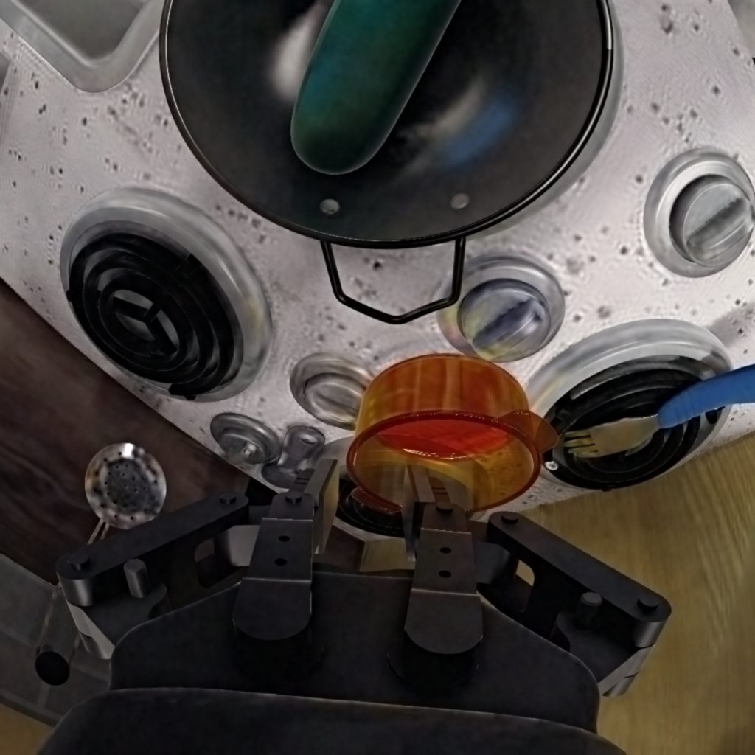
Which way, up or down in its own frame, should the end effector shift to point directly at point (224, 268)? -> up
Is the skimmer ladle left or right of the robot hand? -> left
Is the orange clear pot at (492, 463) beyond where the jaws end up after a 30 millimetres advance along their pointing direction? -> yes
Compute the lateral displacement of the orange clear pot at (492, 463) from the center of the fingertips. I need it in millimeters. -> right: 63 millimetres
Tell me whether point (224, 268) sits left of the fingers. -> yes
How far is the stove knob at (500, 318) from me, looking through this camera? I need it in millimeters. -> 146 millimetres
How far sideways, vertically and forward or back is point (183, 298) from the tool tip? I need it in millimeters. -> left: 83 millimetres, up: 76 millimetres, forward: 18 millimetres
